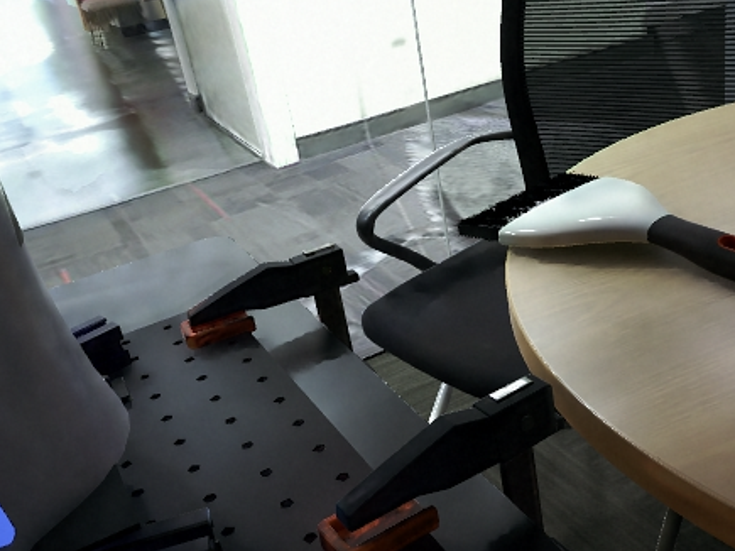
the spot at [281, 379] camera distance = 17.3 in
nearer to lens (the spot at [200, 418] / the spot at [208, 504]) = the spot at [208, 504]
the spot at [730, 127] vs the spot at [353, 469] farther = the spot at [730, 127]
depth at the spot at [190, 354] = 19.0 in
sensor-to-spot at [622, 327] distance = 23.7 in
